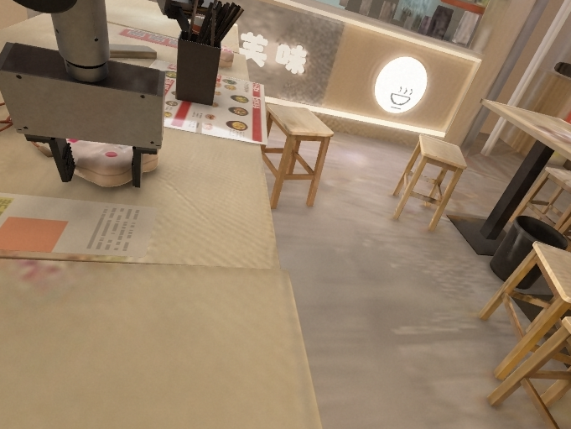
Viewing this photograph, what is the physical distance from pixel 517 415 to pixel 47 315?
1.46 meters

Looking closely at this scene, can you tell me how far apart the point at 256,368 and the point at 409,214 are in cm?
200.1

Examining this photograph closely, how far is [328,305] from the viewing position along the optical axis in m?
1.45

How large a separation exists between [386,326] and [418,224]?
0.88 meters

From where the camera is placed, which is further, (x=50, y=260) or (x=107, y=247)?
(x=107, y=247)

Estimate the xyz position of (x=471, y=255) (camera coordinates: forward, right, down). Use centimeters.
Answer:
(196.6, 104.8, 23.0)

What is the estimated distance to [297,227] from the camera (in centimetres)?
182.4

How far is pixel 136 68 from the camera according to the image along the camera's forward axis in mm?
406

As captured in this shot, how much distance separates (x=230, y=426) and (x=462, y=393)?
1234 millimetres

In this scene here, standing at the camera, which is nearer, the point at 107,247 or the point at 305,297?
the point at 107,247

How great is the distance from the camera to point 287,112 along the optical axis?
185.3 centimetres

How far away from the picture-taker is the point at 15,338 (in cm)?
33.7

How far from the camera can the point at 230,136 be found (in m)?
0.75

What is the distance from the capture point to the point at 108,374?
12.89 inches

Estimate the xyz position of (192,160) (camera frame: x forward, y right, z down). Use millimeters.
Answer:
(640, -155, -93)

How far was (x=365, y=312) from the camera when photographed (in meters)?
1.46

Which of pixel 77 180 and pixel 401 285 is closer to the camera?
pixel 77 180

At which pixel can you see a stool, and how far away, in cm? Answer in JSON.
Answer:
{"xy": [292, 124], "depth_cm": 172.7}
